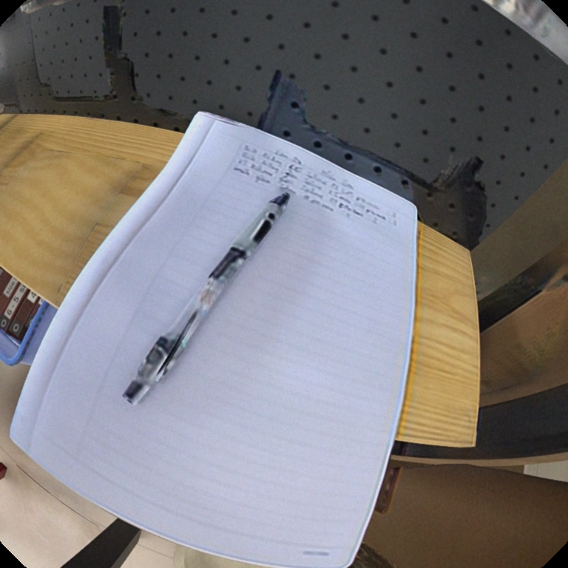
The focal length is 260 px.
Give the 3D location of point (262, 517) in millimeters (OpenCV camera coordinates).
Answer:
(-9, 100, 82)

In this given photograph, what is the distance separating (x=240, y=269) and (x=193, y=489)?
108 millimetres

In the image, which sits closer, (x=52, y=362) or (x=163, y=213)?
(x=52, y=362)

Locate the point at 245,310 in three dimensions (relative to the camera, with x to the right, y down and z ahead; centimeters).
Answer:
(-1.8, 1.3, 12.6)

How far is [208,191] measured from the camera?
0.153 meters

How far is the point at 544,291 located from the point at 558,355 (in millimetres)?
167

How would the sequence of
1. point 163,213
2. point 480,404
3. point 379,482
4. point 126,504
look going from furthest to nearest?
point 480,404
point 163,213
point 379,482
point 126,504

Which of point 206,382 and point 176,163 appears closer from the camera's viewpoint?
point 206,382

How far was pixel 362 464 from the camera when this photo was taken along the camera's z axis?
101mm

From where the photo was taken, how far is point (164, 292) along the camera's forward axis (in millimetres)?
121

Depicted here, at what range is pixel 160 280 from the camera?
12.3 centimetres

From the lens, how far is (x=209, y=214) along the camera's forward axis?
0.482 ft

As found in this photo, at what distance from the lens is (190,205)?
147mm

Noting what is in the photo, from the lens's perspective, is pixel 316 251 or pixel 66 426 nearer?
pixel 66 426

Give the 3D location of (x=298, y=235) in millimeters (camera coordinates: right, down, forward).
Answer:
(8, -28, 152)

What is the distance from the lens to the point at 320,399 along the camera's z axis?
113mm

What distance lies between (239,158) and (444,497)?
0.896 ft

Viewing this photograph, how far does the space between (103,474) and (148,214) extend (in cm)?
13.9

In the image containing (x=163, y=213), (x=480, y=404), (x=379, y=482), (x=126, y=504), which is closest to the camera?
(x=126, y=504)

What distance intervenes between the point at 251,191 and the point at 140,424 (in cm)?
14.2

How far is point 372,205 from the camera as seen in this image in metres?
0.177

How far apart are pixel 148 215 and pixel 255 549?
18.3cm

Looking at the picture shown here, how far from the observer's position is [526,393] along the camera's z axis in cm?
32.8
